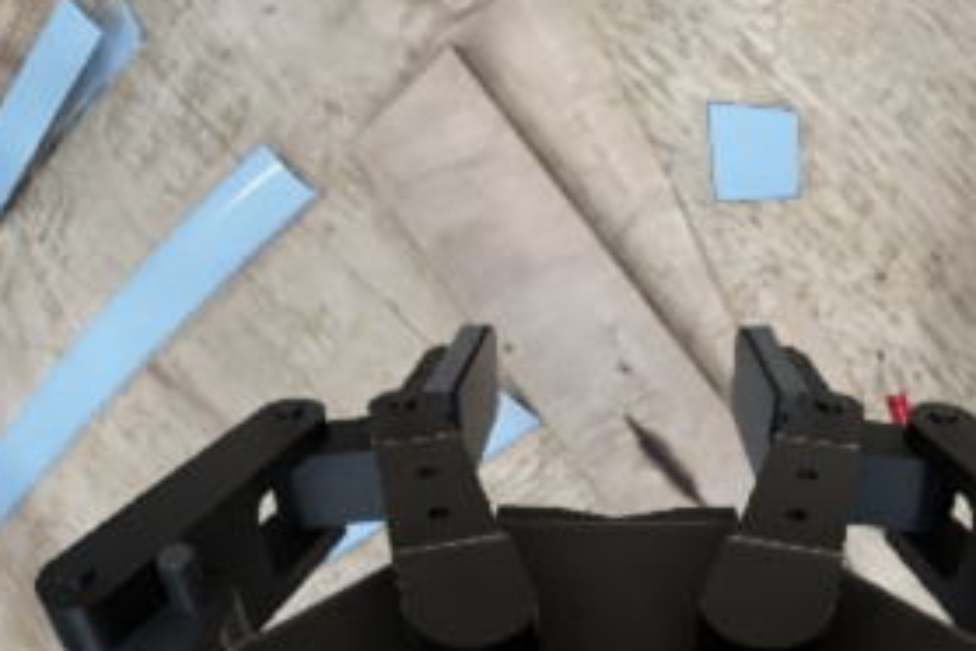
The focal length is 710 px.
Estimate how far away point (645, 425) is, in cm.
28.8
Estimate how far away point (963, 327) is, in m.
0.293
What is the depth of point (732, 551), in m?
0.063
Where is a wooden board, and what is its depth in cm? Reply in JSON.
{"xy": [505, 232], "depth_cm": 27.5}
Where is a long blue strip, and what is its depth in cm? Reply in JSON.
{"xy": [54, 407], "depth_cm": 31.9}
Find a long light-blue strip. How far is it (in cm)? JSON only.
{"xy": [8, 159], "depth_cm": 28.7}
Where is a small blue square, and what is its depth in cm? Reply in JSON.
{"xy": [750, 166], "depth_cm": 28.1}
